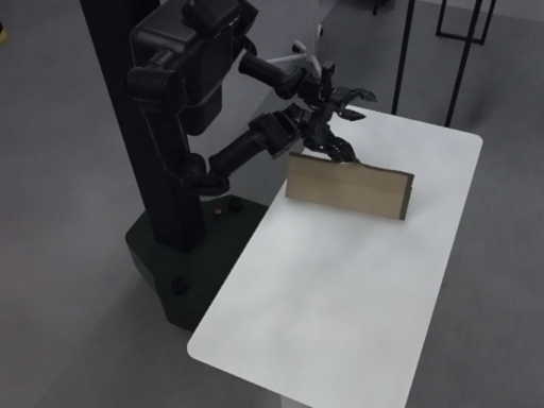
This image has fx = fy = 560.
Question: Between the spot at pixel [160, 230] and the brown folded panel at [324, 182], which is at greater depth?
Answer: spot at pixel [160, 230]

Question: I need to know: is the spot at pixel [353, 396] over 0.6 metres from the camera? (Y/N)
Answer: Y.

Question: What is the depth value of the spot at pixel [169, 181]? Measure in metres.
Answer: 2.01

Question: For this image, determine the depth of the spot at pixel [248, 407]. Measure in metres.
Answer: 2.20

